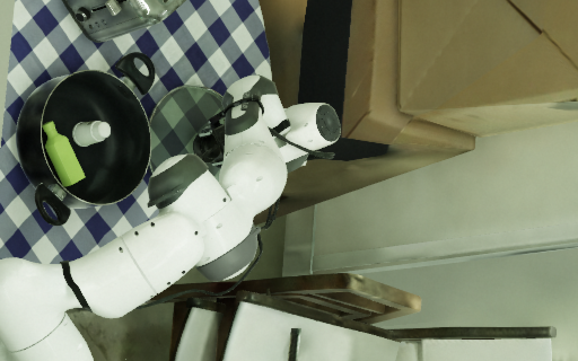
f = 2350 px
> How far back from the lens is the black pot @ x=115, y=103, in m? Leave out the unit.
4.29
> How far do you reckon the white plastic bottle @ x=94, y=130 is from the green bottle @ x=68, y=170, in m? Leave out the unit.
0.09
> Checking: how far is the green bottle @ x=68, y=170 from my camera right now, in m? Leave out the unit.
4.22
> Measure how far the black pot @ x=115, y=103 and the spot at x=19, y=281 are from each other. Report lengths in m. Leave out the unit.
0.72
